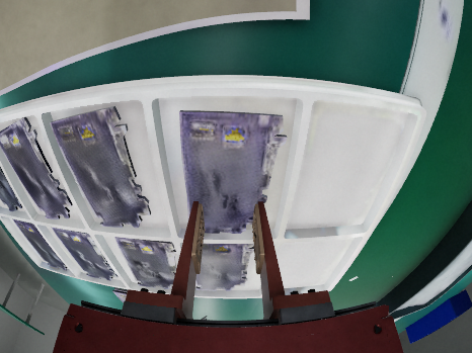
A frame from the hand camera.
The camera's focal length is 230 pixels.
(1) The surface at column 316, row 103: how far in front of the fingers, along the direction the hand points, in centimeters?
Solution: 0.6
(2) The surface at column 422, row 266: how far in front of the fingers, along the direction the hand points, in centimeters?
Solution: 0.6
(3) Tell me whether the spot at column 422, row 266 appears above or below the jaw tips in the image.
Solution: Below
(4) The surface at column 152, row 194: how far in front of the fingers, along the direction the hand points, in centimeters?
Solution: 0.7
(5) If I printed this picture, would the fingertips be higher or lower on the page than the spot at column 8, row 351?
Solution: Higher
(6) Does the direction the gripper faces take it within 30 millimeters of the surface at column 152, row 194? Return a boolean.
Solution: False
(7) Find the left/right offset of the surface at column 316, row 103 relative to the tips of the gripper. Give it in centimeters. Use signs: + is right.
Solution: +4.6
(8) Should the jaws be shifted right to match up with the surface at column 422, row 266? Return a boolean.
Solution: True
